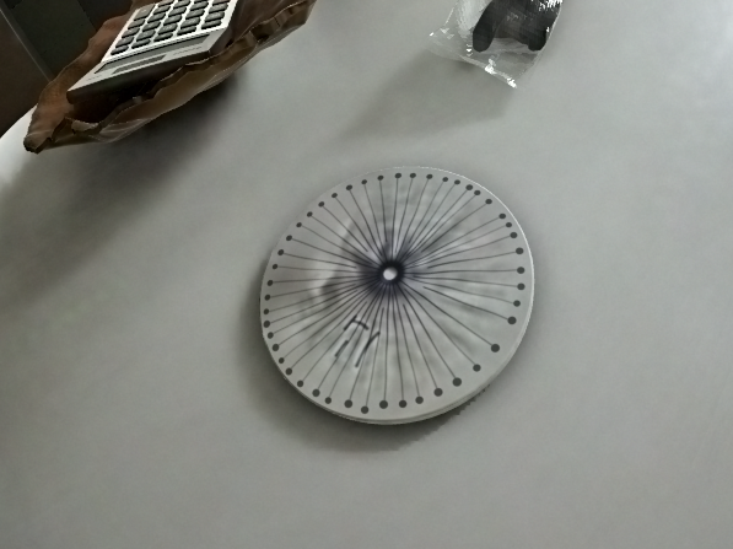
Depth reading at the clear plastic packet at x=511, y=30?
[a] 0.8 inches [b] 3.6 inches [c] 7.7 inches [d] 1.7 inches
[c] 7.7 inches
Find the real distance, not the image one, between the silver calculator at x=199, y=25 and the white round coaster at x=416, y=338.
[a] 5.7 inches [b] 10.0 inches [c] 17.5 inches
[b] 10.0 inches
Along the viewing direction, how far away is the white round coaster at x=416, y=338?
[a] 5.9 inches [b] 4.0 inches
[a] 5.9 inches
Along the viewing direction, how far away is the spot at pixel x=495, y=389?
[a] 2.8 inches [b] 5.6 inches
[b] 5.6 inches
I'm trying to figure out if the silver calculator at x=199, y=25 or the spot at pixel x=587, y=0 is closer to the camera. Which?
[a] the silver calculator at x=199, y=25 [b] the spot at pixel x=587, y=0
[b] the spot at pixel x=587, y=0
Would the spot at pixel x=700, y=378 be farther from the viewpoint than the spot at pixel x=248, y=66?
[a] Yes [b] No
[b] No
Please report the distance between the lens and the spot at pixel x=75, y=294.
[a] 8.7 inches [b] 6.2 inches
[a] 8.7 inches
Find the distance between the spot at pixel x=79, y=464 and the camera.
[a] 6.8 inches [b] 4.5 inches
[a] 6.8 inches
